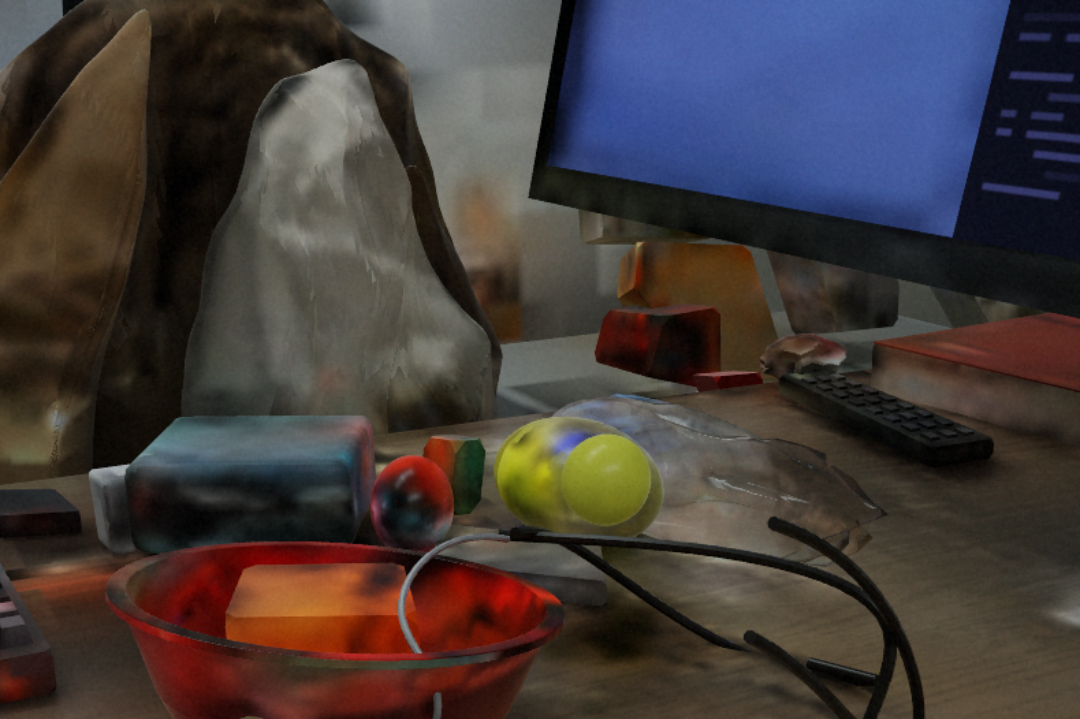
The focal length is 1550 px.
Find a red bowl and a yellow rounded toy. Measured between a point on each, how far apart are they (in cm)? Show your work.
Red bowl: at (297, 640), depth ≈ 50.8 cm
Yellow rounded toy: at (574, 475), depth ≈ 70.9 cm
Offset across the image ≈ 11.9 cm
Depth offset = 70.9 − 50.8 = 20.1 cm
Total distance = √(offset across the image² + depth offset²) = √(11.9² + 20.1²) = 23.4 cm
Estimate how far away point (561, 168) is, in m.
0.867
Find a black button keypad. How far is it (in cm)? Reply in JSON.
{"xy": [849, 406], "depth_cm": 97.1}
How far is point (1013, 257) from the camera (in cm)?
60.7
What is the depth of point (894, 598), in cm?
69.5
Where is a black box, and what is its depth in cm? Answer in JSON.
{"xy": [15, 506], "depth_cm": 80.9}
